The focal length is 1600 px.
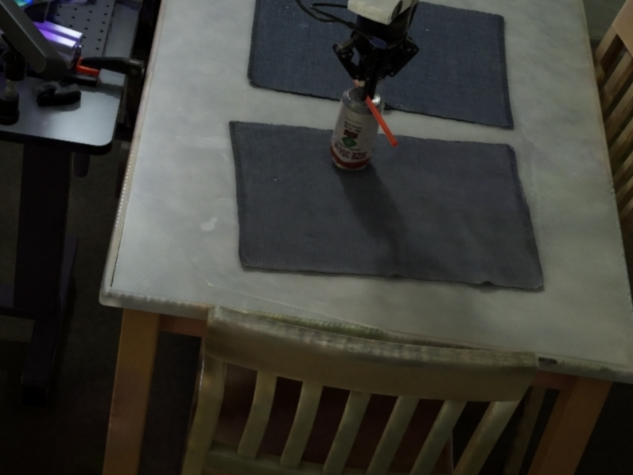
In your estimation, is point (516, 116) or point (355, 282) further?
point (516, 116)

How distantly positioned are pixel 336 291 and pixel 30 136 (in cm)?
53.6

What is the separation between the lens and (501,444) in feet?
10.160

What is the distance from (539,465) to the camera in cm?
240.0

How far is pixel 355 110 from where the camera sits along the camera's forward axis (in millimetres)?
2346

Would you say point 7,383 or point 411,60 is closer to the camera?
point 411,60

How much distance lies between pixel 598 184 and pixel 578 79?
0.285 meters

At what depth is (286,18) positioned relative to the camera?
2703mm

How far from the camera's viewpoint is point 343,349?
1.947m

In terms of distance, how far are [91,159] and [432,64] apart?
1.097 meters

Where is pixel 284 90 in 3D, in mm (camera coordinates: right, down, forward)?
(-51, -234, 2551)

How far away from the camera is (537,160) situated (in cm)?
253.3

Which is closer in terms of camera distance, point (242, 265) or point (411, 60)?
point (242, 265)

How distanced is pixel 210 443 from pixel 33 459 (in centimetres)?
75.5

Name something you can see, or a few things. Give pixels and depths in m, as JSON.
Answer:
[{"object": "dark grey placemat", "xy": [416, 207], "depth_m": 2.388}, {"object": "chair", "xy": [269, 382], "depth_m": 2.055}]

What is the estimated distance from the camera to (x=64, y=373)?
3.040 metres

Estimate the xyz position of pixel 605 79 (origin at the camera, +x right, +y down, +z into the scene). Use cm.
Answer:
(74.4, -40.5, 411.5)

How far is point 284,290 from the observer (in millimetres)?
2207
